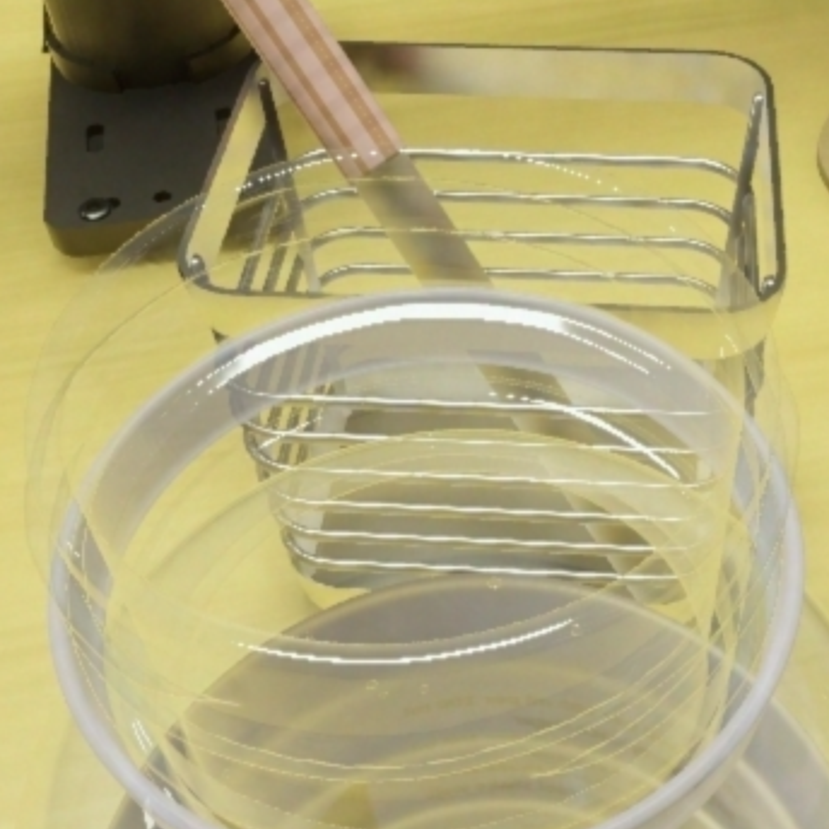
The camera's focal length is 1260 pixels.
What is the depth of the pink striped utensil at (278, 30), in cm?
24.8
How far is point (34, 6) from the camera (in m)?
0.474
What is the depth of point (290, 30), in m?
0.245
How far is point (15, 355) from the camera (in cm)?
35.4
